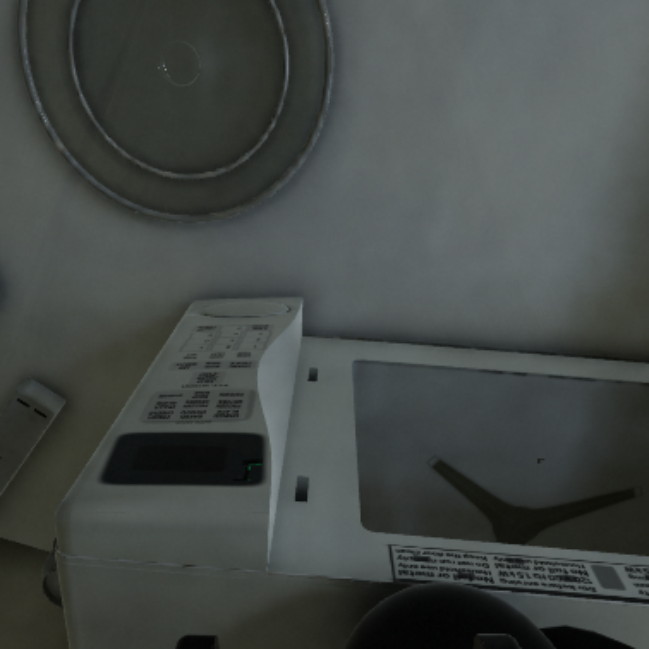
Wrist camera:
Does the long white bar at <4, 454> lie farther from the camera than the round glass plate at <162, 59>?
yep
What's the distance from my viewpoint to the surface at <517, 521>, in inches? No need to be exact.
around 22 inches
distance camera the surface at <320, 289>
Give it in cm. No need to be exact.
around 54 centimetres
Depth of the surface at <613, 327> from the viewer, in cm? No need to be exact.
around 55 centimetres
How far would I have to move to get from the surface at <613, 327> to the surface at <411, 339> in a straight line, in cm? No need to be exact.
around 18 centimetres
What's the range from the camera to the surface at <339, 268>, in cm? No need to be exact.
around 54 centimetres
